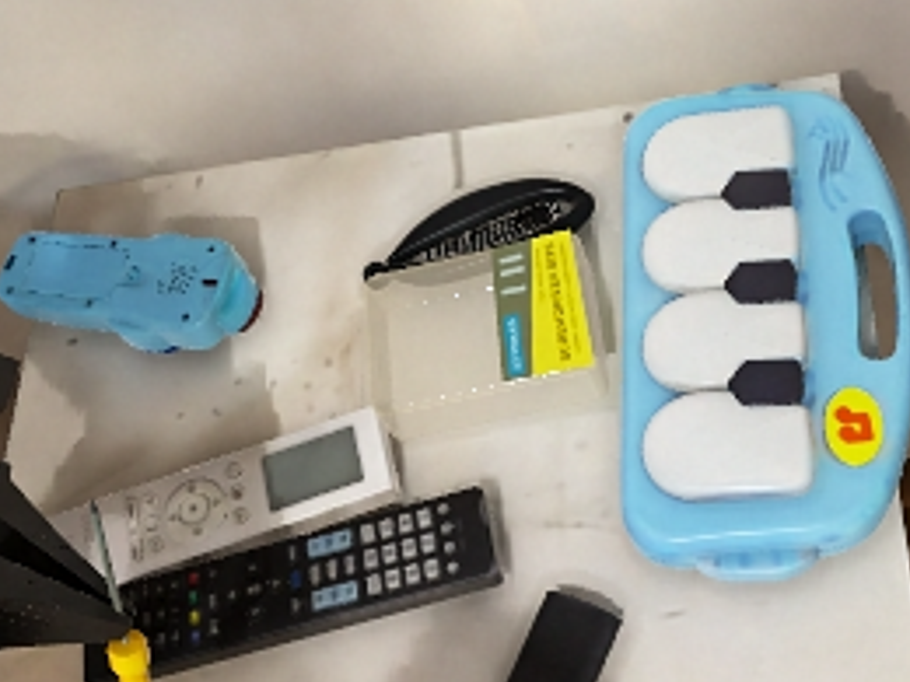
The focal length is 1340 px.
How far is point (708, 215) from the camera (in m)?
0.688
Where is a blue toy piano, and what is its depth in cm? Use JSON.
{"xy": [761, 361], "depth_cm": 64.1}
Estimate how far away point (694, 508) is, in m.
0.624
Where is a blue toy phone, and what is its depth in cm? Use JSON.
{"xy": [204, 285], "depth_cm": 74.9}
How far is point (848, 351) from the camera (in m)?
0.646
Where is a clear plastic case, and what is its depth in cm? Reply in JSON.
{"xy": [421, 344], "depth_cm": 68.9}
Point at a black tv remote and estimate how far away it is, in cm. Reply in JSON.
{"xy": [299, 575], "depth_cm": 66.0}
